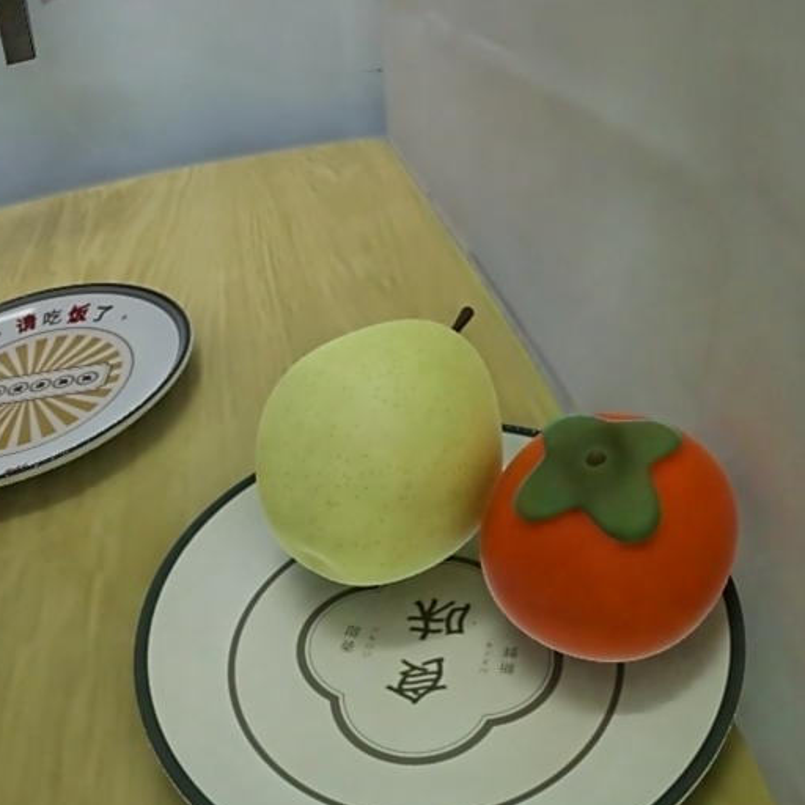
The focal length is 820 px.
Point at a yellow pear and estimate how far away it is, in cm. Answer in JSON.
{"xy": [415, 464], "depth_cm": 21.5}
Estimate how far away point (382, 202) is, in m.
0.53
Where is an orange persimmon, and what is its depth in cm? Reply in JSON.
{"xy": [607, 499], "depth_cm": 19.4}
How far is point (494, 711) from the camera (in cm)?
21.9
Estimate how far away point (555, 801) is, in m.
0.19
